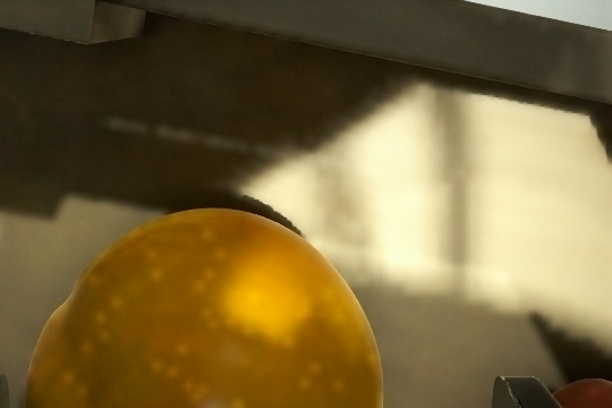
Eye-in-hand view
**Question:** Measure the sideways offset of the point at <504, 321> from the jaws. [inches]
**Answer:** Right by 2.2 inches.

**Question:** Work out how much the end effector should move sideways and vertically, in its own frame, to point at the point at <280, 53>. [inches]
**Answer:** Right by 0.2 inches, then up by 2.4 inches.

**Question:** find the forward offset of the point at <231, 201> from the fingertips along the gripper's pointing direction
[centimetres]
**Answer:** 2.2 centimetres.

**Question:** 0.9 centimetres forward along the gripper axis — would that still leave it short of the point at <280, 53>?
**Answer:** Yes.

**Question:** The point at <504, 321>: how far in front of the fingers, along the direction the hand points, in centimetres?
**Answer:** 2.2 centimetres.

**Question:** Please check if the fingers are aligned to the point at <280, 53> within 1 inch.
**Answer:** No.

